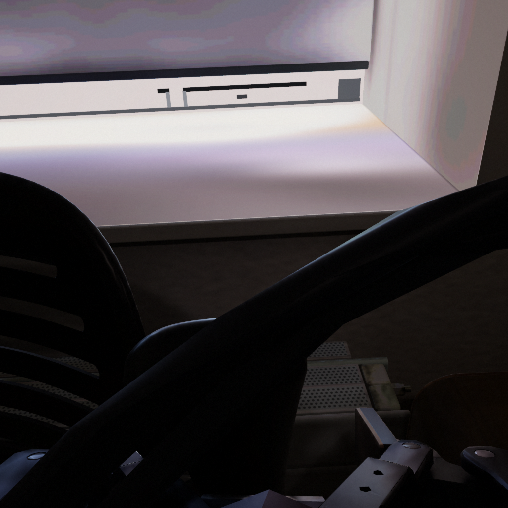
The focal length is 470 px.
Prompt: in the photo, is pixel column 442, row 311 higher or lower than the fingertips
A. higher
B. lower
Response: A. higher

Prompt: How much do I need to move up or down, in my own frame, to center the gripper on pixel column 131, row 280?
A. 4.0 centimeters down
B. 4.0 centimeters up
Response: B. 4.0 centimeters up

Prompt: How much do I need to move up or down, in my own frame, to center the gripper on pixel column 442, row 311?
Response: 0.1 centimeters up

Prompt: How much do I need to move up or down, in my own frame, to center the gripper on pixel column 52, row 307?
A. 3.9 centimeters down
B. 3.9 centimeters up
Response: B. 3.9 centimeters up

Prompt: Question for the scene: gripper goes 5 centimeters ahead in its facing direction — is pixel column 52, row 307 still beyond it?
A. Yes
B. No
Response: A. Yes

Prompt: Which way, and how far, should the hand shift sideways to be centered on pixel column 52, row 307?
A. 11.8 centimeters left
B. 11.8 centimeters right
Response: A. 11.8 centimeters left

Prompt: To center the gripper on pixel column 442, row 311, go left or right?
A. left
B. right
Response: B. right

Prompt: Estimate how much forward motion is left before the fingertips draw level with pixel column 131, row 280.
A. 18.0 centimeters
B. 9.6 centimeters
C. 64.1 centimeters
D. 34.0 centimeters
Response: D. 34.0 centimeters

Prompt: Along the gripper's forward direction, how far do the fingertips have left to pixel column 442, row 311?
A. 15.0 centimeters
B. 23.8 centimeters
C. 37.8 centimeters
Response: C. 37.8 centimeters

